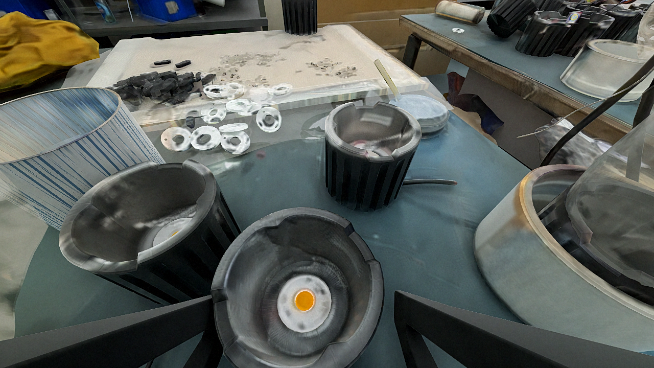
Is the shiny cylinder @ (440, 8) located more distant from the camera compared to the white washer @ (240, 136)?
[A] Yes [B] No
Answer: A
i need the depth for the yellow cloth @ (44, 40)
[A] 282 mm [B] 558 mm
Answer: A
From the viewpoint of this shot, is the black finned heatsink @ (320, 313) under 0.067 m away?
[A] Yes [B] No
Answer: B
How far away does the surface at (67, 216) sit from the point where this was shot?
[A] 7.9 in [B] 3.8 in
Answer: B
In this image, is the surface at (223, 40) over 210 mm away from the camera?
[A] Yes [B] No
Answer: A
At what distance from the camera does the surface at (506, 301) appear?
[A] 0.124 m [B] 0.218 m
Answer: A
